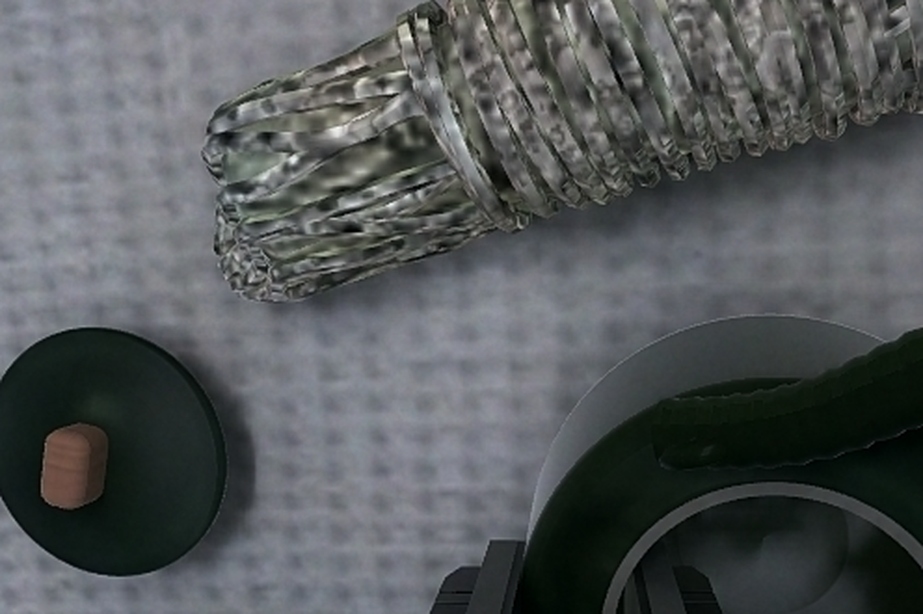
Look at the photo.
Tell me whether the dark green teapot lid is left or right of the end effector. left
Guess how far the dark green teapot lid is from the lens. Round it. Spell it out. nineteen centimetres
